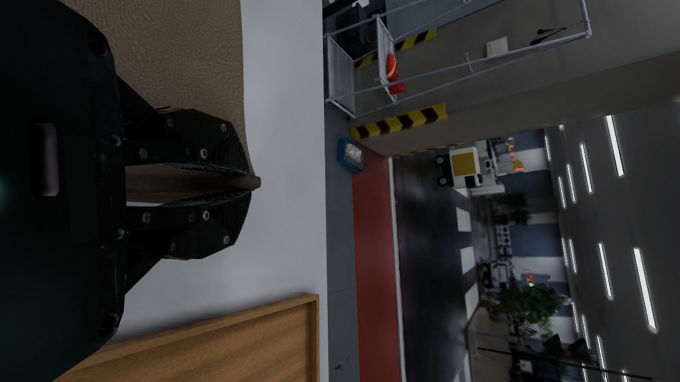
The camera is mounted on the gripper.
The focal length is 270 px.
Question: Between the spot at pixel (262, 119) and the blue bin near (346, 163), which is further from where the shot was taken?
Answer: The blue bin near (346, 163)

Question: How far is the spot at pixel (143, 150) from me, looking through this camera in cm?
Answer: 9.4 cm

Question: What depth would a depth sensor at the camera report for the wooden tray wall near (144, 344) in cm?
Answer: 26.9 cm

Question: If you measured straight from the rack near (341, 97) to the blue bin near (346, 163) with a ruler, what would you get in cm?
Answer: 49.9 cm

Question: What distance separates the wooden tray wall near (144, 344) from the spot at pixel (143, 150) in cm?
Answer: 27.1 cm

